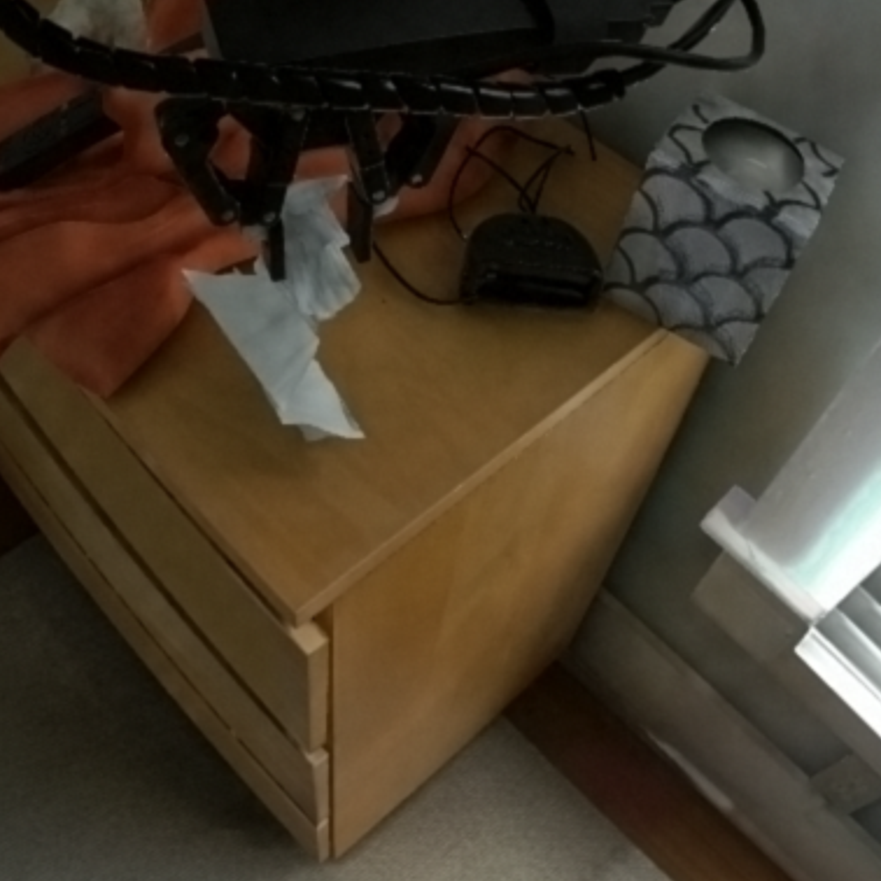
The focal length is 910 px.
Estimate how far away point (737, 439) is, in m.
0.852
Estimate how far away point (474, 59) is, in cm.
26.4
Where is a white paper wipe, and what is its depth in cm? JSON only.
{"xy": [280, 353], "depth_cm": 47.9}
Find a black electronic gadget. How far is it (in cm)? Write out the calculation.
Pixel: (534, 271)
Endpoints: (461, 257), (603, 268)
Span in pixels = √((603 - 461)² + (268 - 257)²) = 142 px
Real span ≈ 9.6 cm
Distance from the camera = focal length × real span / span in pixels = 910 × 9.6 / 142 = 61.5 cm
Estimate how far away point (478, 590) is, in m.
0.716
